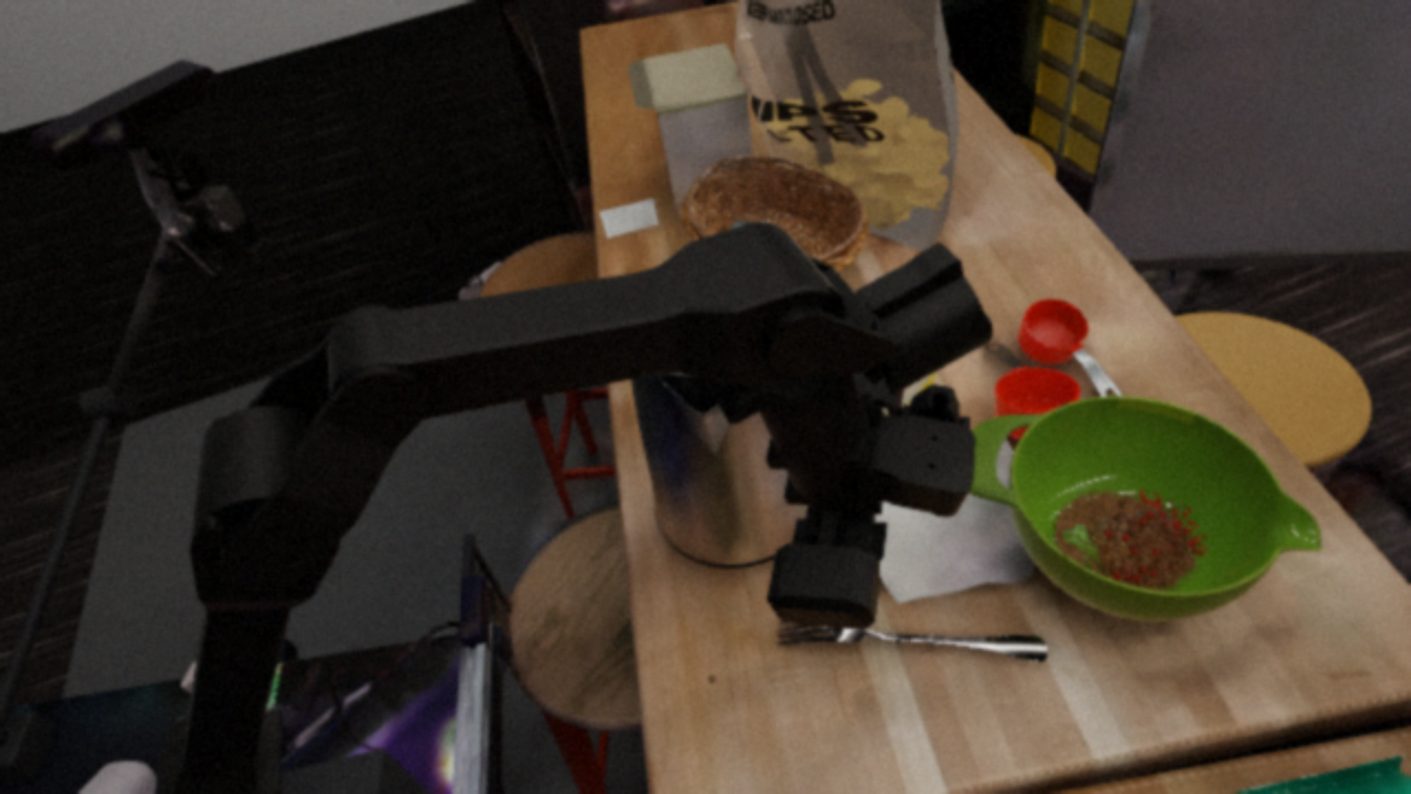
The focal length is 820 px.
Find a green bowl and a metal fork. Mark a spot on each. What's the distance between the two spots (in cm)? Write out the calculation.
Green bowl: pixel (1222, 503), depth ≈ 64.6 cm
Metal fork: pixel (1032, 649), depth ≈ 62.0 cm
Offset in the image plane ≈ 19.3 cm
Depth offset = 64.6 - 62.0 = 2.6 cm
Distance = sqrt(offset in the image plane^2 + depth offset^2) = sqrt(19.3^2 + 2.6^2) = 19.5 cm
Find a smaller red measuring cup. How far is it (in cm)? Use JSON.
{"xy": [1052, 334], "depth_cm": 84.2}
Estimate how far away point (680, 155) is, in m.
1.04
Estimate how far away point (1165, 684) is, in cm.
59.2
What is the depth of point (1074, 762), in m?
0.56
